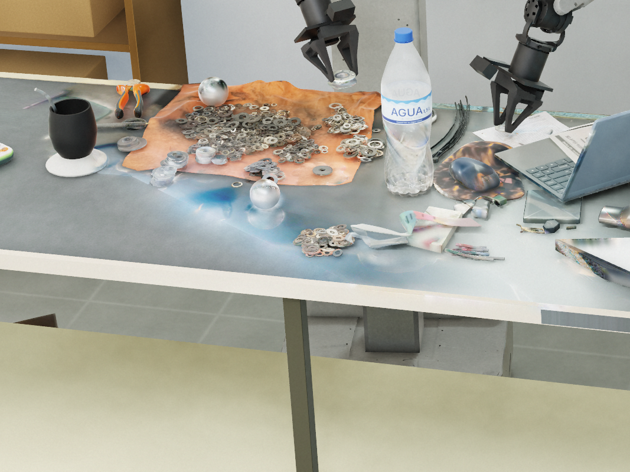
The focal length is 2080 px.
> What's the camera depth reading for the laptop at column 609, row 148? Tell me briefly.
The camera is 10.9ft from the laptop at column 609, row 148.
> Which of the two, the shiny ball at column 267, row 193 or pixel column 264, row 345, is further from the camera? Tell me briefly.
It would be pixel column 264, row 345.
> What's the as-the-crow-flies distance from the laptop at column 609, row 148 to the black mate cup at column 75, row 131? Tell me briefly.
~3.1ft
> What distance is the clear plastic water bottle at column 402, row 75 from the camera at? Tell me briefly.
Maybe 11.1ft.
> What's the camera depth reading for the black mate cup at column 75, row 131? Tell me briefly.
Around 11.9ft.
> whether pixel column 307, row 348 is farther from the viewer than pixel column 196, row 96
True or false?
False.
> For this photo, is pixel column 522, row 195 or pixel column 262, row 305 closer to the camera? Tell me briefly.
Pixel column 522, row 195 is nearer the lens.
